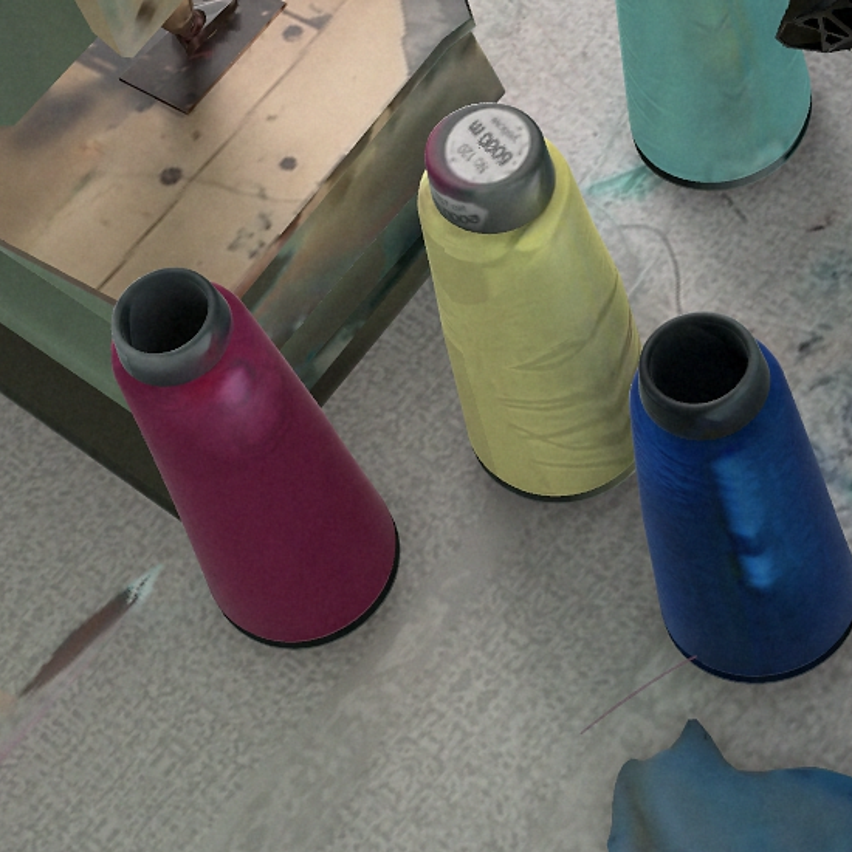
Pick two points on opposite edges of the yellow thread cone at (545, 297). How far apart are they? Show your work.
True span ≈ 6.1 cm
Edges: (441, 323), (621, 279)
Span in pixels = √((621 - 441)² + (323 - 279)²) = 185 px
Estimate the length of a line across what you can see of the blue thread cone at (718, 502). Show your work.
True span ≈ 5.7 cm
Edges: (644, 527), (819, 469)
Span in pixels = √((819 - 644)² + (527 - 469)²) = 184 px
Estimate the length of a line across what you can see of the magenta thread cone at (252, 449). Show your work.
True span ≈ 5.8 cm
Edges: (173, 503), (318, 406)
Span in pixels = √((318 - 173)² + (503 - 406)²) = 174 px
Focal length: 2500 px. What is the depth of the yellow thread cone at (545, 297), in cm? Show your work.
Depth = focal length · true span / span in pixels = 2500 · 6.1 / 185 = 82.4 cm
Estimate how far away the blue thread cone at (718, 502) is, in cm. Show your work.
Depth = focal length · true span / span in pixels = 2500 · 5.7 / 184 = 77.4 cm
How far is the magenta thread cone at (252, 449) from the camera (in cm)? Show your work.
Depth = focal length · true span / span in pixels = 2500 · 5.8 / 174 = 83.3 cm
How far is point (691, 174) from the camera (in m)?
0.935
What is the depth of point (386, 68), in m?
0.890
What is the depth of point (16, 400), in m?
0.969
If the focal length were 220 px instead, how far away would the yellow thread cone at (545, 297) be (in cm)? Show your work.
Depth = focal length · true span / span in pixels = 220 · 6.1 / 185 = 7.3 cm
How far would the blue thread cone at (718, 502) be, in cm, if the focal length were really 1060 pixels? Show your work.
Depth = focal length · true span / span in pixels = 1060 · 5.7 / 184 = 32.8 cm
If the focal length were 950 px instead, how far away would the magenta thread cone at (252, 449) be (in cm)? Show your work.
Depth = focal length · true span / span in pixels = 950 · 5.8 / 174 = 31.7 cm
